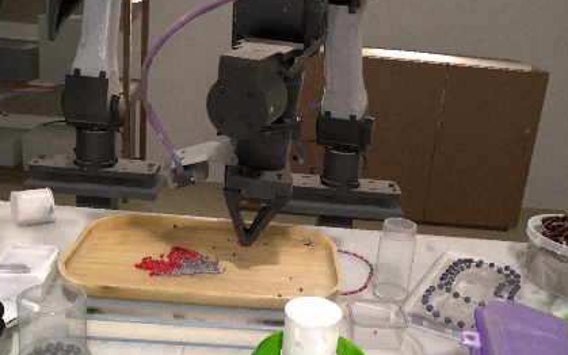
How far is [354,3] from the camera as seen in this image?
0.831 metres

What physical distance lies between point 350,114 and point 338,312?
1.565ft

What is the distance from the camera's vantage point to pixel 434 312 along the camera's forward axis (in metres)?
0.714

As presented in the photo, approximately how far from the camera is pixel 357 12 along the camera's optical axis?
84.6 centimetres

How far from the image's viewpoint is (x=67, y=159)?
1.070m

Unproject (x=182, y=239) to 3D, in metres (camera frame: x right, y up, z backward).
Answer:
(-0.129, -0.079, -0.826)

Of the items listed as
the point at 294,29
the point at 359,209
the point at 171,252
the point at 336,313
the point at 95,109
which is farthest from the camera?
the point at 359,209

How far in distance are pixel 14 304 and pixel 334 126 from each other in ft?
1.701

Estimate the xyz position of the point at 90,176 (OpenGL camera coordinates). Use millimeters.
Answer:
(-325, 1, -1092)

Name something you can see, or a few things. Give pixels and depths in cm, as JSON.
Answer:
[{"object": "large purple box", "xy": [506, 331], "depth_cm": 54.2}, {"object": "clear jar", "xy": [396, 240], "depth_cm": 74.9}, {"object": "clear cylinder", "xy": [41, 332], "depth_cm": 55.0}, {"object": "white cylinder", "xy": [304, 315], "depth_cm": 53.6}, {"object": "wooden tray", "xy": [99, 255], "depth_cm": 76.0}]

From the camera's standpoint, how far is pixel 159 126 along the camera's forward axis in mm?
621

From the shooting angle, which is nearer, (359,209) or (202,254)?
(202,254)

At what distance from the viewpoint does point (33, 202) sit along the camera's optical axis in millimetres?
883

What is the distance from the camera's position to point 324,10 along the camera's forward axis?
1.996 feet

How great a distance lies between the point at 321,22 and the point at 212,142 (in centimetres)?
17.9

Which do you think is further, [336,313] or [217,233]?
[217,233]

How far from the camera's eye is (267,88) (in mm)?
564

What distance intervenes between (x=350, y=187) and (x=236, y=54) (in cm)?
52.0
